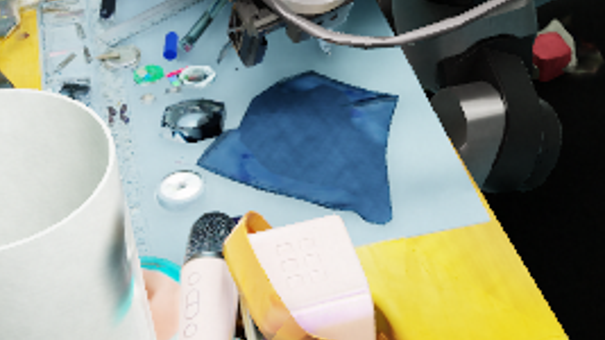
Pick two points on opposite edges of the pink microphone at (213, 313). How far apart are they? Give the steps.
Actual span ≈ 3.1 cm
Edge pixels: (179, 313), (235, 313)
Span in the image = 235 − 179 = 56 px
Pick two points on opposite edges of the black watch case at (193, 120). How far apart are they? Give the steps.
Actual span ≈ 4.7 cm
Edge pixels: (161, 120), (224, 120)
Span in the image = 224 − 161 = 63 px
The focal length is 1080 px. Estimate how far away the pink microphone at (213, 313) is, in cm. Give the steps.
Distance = focal length × actual span ÷ span in the image = 1080 × 3.1 ÷ 56 = 59.8 cm
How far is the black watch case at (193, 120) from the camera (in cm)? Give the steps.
Distance = focal length × actual span ÷ span in the image = 1080 × 4.7 ÷ 63 = 80.6 cm
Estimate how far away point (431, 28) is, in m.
0.505
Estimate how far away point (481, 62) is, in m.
0.982
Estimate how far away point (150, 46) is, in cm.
91.0
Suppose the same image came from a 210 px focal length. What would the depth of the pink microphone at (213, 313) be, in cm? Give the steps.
Distance = focal length × actual span ÷ span in the image = 210 × 3.1 ÷ 56 = 11.6 cm
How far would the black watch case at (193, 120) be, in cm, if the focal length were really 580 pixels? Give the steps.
Distance = focal length × actual span ÷ span in the image = 580 × 4.7 ÷ 63 = 43.3 cm
